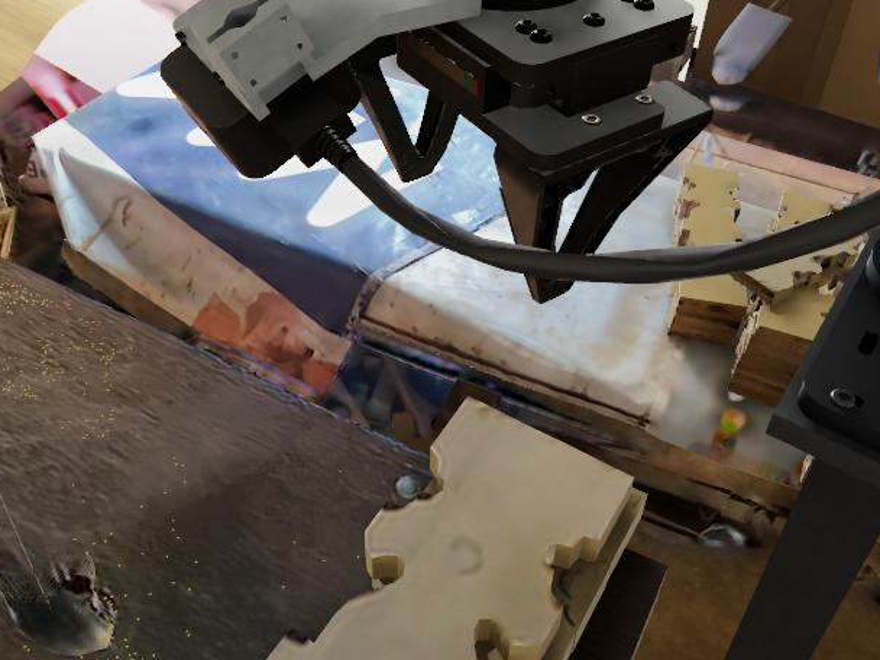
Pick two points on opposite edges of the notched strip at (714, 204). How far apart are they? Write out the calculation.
Physical span: about 6.4 cm
Opposite edges: (681, 204), (741, 204)
Span in pixels = 741 - 681 = 60 px
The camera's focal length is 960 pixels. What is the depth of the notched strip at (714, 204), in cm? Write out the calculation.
Depth = focal length * physical span / span in pixels = 960 * 6.4 / 60 = 102.4 cm
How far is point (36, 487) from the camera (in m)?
0.337
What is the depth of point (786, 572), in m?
0.537
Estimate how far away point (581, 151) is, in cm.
25.2
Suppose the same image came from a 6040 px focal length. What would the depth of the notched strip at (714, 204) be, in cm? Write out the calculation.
Depth = focal length * physical span / span in pixels = 6040 * 6.4 / 60 = 644.3 cm
